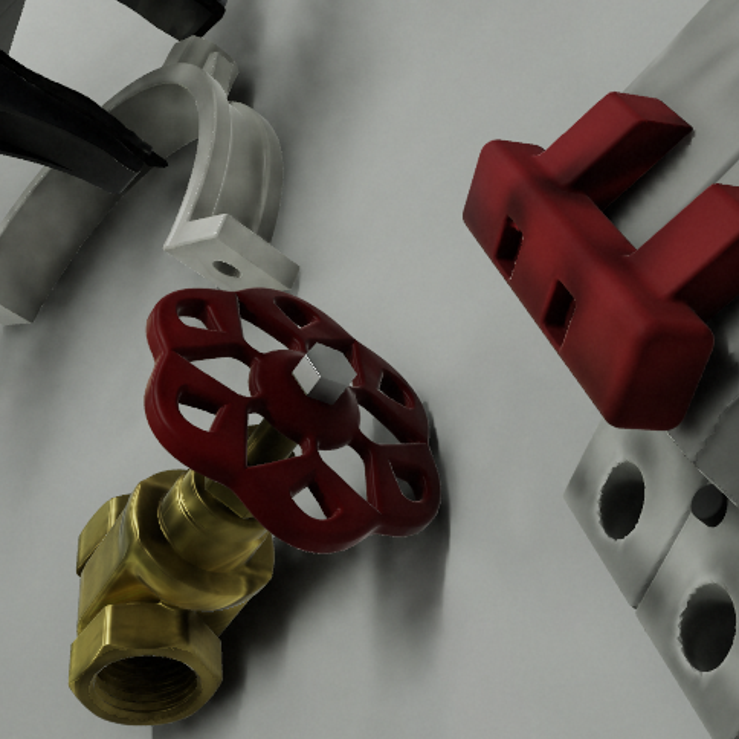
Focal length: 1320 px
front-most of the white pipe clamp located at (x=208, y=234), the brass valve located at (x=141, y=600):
The brass valve.
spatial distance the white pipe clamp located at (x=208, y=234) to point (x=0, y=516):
0.103 metres.
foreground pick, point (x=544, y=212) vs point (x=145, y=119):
Point (x=544, y=212).
